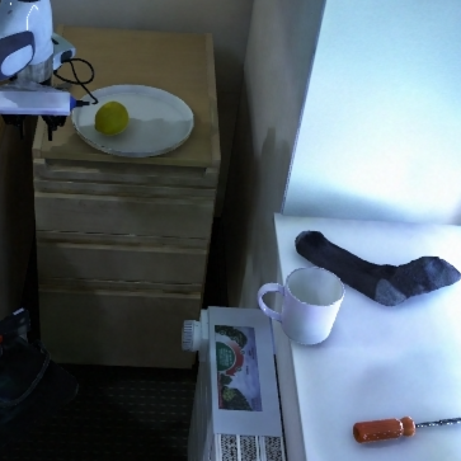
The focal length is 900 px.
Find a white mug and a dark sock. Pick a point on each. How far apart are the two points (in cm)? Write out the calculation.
White mug: at (315, 296), depth: about 146.4 cm
Dark sock: at (356, 269), depth: about 156.1 cm
Difference across the image: about 9.6 cm
Depth difference = 156.1 - 146.4 = 9.7 cm
Total distance = sqrt(difference across the image^2 + depth difference^2) = sqrt(9.6^2 + 9.7^2) = 13.6 cm
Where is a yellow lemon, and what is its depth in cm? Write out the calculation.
Position in the image: (109, 123)
Edges: (104, 134), (119, 103)
Size in the image = sqrt((119 - 104)^2 + (134 - 103)^2) = 34 px
Actual size: about 7.3 cm
Distance from the camera = focal length * actual size / size in the image = 900 * 7.3 / 34 = 193.2 cm
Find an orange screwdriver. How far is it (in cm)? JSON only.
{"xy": [408, 426], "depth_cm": 130.0}
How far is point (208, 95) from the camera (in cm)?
205.8
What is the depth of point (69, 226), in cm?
197.1
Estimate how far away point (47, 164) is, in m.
1.880
